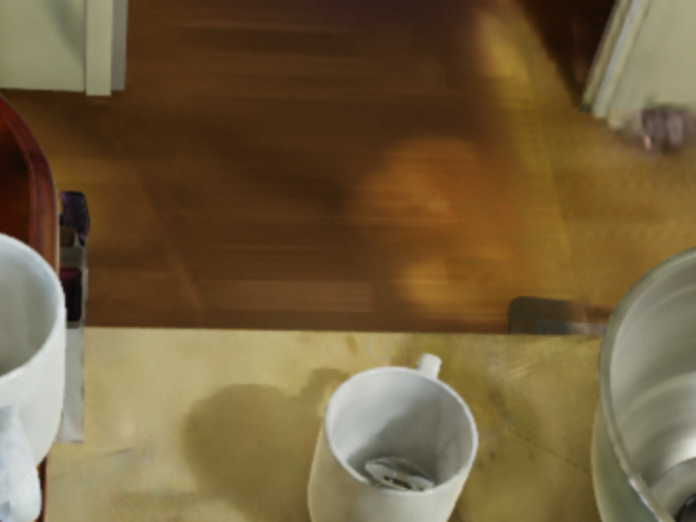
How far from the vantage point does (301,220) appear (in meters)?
2.22

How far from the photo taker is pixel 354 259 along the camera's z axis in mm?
2188

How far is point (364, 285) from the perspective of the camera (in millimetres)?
2156

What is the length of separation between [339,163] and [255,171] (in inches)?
5.56

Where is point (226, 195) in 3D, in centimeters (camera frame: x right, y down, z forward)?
(-19.2, -10.2, 223.5)

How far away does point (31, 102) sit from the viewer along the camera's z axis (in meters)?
2.31

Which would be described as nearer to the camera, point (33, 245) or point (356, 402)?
point (33, 245)

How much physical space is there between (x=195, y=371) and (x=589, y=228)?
59.73 inches

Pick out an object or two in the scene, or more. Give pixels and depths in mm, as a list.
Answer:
- silver utensil (379,469): 809 mm

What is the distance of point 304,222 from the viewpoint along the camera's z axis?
2.22 meters

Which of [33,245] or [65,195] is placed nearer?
[33,245]

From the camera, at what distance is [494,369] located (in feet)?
2.99

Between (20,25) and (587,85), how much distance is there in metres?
0.96

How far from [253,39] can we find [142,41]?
0.634ft

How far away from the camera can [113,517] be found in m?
0.80

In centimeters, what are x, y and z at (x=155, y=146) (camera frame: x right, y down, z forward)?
(-30.9, -18.5, 228.3)

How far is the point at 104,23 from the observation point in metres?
2.22

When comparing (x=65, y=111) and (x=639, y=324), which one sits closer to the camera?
(x=639, y=324)
